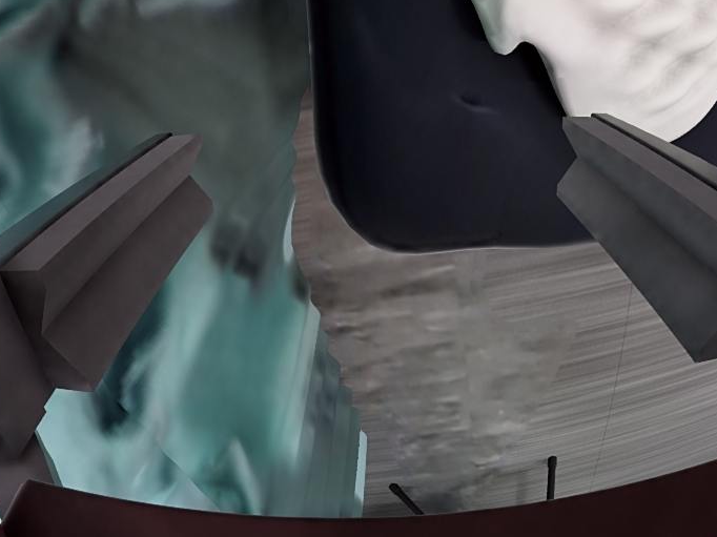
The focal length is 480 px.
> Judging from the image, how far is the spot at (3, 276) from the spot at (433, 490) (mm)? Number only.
1485
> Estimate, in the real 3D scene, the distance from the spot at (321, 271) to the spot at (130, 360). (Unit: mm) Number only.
563
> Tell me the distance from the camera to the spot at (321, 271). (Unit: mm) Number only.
886
